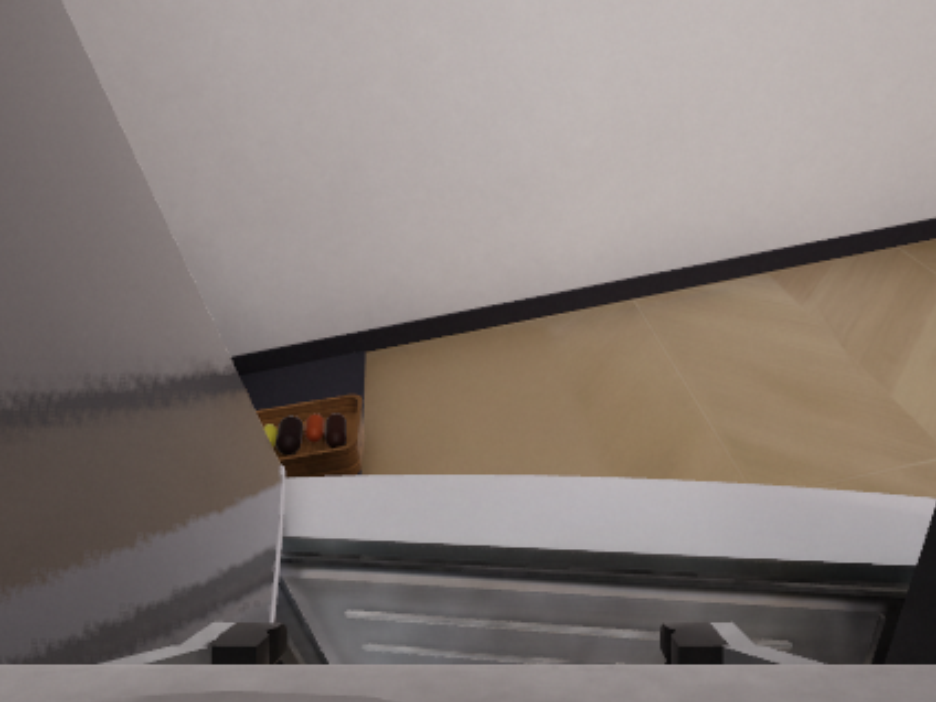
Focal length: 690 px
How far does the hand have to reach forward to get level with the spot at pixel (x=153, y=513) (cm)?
18.3 cm in the pointing direction.
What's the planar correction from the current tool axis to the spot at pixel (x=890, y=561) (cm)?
Go 25.4 cm to the right and 5.1 cm down.
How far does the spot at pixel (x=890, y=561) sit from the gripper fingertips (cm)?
I'd put it at 40.4 cm.
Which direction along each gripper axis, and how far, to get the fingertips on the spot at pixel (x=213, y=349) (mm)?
The hand-frame displacement from the fingertips to the spot at pixel (x=213, y=349) is 199 mm to the left, 90 mm up and 317 mm forward.
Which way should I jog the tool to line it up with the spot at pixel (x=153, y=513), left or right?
Left, I think.
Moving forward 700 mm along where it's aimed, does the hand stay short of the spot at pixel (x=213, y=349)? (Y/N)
N
